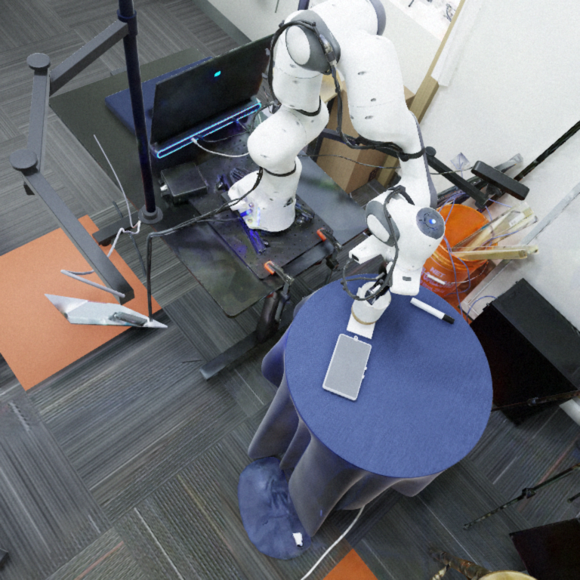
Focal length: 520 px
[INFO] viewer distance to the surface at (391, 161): 2.67 m
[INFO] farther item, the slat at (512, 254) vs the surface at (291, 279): The slat at (512, 254)
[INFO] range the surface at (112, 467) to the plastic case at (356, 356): 1.06 m
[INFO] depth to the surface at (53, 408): 1.96 m
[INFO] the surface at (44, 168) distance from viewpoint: 2.50 m
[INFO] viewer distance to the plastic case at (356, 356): 1.43 m
